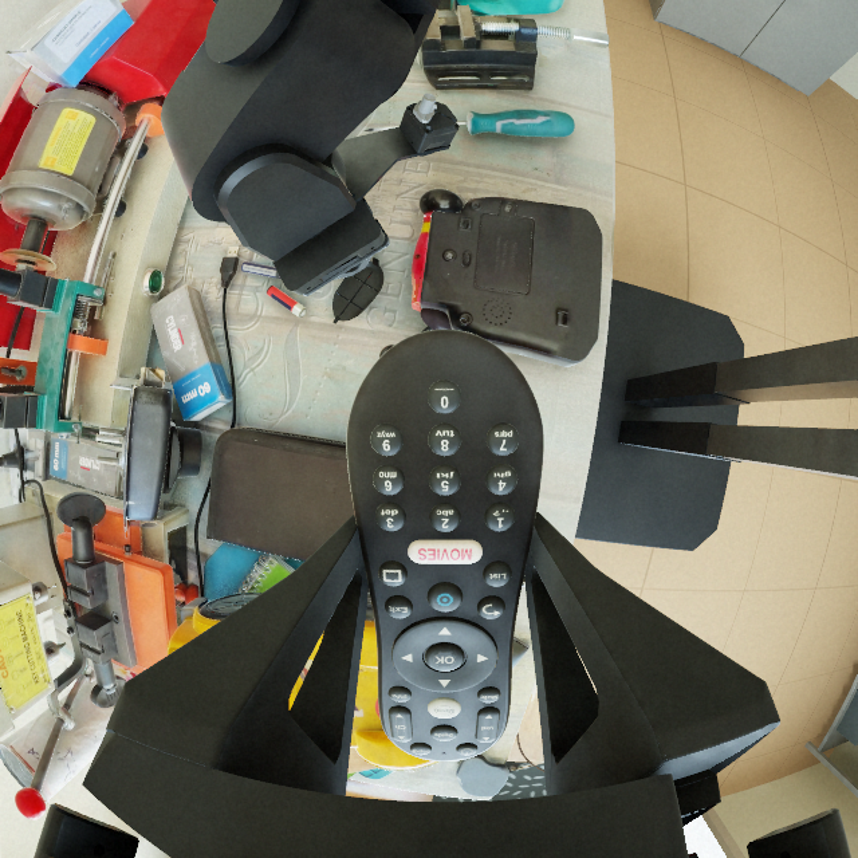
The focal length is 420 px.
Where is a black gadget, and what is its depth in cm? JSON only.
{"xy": [498, 246], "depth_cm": 31.0}
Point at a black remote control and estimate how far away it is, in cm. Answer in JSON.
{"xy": [449, 457], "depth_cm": 9.4}
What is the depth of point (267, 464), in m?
0.34
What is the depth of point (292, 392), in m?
0.36
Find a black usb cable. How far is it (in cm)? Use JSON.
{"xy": [232, 258], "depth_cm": 35.6}
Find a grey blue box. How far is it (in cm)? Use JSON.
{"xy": [185, 353], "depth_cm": 33.9}
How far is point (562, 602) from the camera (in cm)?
7.3
